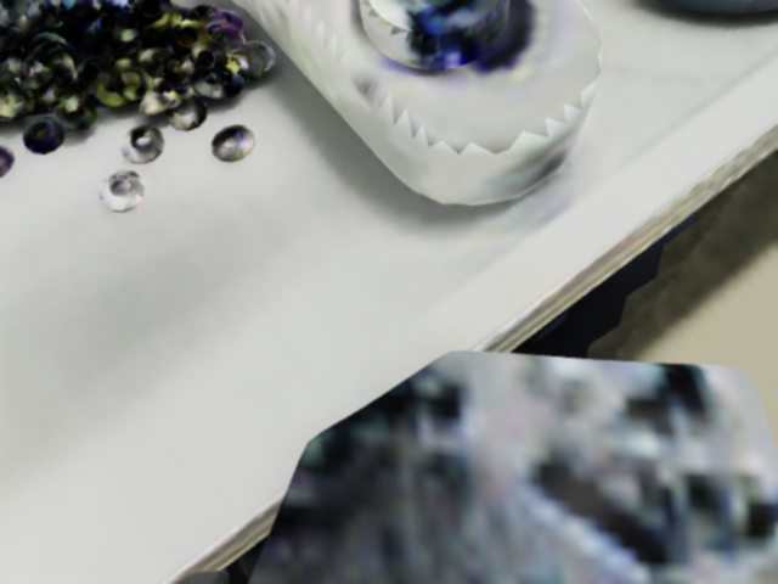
Question: What's the image-vertical offset of the small ring at (142, 138) from the gripper's line in the wrist camera? In mm, please. Return JSON. Count down as positive.
Answer: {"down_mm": -60}

Question: What distance separates the small ring at (142, 138) from the camera? In mm, please. Return JSON.
Answer: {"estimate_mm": 179}

Question: Identify whether the small ring at (142, 138) is left or right of the gripper in the image. Return JSON.
Answer: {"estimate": "left"}

